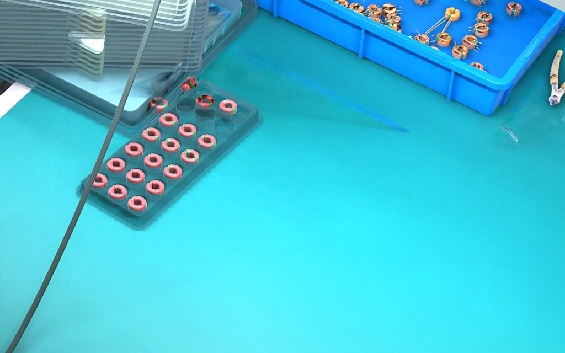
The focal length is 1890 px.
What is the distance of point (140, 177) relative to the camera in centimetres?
240.2

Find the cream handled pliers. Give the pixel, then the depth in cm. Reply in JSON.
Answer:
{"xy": [554, 78], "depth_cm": 263.5}

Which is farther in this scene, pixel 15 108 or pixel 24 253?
pixel 15 108

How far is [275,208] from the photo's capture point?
2.415m

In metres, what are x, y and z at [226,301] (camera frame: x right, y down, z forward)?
(-0.068, 0.152, 2.292)

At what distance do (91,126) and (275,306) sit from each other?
0.381m

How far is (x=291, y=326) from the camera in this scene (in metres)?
2.275

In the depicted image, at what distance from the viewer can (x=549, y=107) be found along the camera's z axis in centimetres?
260.8

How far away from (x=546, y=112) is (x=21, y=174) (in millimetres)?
725

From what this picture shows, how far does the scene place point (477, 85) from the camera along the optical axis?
8.365 ft

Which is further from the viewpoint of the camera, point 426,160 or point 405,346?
point 426,160

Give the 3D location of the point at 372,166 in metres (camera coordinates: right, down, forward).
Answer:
(0.118, -0.013, 2.487)

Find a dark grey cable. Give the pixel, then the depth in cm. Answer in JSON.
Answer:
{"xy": [105, 149], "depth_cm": 224.7}

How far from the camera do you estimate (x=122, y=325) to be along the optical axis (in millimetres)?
2249

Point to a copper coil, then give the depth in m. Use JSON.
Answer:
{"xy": [451, 15], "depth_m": 2.703}

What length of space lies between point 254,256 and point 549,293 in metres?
0.370

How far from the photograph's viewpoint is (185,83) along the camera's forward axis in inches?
100.24

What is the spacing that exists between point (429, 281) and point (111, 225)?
15.81 inches

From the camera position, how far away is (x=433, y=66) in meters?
2.571

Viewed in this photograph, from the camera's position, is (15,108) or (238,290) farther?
(15,108)
